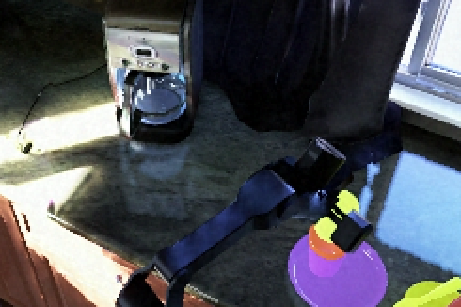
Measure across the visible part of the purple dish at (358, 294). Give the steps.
Real span: about 18.3 cm
Opposite edges: (289, 272), (387, 282)
Span in pixels = sqrt((387 - 289)^2 + (282 - 272)^2) = 99 px
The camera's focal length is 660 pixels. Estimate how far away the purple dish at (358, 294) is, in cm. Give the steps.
Distance from the camera = focal length * real span / span in pixels = 660 * 18.3 / 99 = 122.0 cm
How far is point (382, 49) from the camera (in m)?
1.34
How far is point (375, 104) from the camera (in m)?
1.40
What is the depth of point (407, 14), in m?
1.29
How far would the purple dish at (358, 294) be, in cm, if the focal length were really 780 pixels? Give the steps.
Distance from the camera = focal length * real span / span in pixels = 780 * 18.3 / 99 = 144.2 cm
